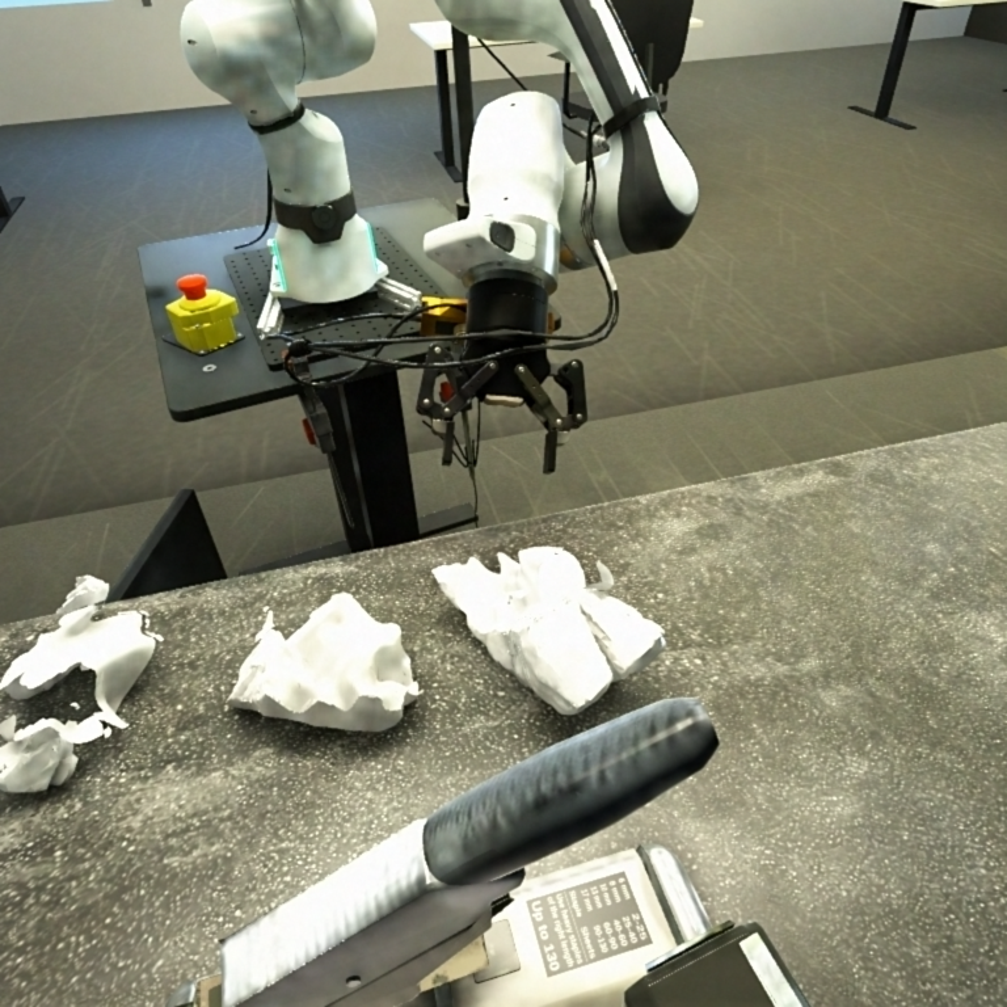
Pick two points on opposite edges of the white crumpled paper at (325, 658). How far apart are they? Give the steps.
Actual size ≈ 11.8 cm
Opposite edges: (258, 644), (411, 676)
Apparent size = sqrt((411 - 258)^2 + (676 - 644)^2) = 156 px
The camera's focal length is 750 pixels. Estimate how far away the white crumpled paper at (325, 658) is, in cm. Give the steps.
Depth = focal length * actual size / apparent size = 750 * 11.8 / 156 = 56.7 cm
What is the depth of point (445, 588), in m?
0.63
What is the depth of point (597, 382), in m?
2.58
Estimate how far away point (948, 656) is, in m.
0.60
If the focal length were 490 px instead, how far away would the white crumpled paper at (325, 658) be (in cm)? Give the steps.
Depth = focal length * actual size / apparent size = 490 * 11.8 / 156 = 37.1 cm
